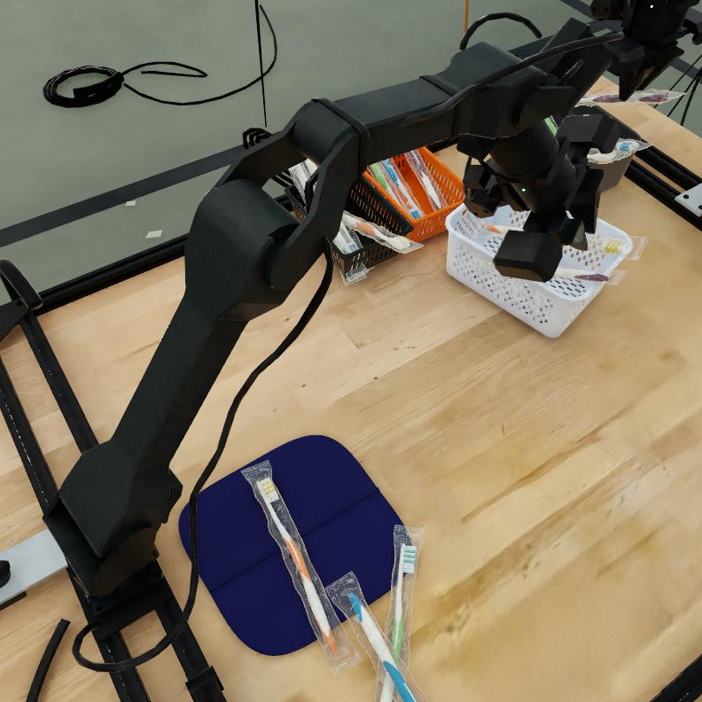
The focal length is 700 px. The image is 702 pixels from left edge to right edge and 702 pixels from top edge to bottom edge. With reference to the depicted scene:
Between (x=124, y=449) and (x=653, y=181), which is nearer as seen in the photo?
(x=124, y=449)

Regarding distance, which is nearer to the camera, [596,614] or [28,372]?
[596,614]

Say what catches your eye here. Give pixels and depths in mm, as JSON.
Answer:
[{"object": "purple toothbrush", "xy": [588, 272], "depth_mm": 807}]

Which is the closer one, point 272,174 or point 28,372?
point 272,174

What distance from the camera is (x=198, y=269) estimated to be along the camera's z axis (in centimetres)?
48.3

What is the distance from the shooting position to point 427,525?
2.367 ft

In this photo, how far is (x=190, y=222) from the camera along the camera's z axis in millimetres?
2053

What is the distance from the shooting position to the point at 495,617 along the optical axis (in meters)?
0.67

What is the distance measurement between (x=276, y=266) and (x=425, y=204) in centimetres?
60.5

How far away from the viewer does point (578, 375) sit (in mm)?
841

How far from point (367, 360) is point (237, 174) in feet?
1.30

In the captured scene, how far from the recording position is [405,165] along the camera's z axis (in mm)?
1041

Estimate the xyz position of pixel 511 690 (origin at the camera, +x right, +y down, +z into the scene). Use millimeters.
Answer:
(142, 300, 633)

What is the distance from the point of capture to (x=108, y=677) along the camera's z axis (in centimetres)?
62.7

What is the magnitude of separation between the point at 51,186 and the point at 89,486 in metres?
1.84

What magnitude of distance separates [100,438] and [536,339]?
52.9 centimetres

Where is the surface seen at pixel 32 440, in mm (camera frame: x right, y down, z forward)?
(-338, 94, 741)

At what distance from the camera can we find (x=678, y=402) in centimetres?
82.2
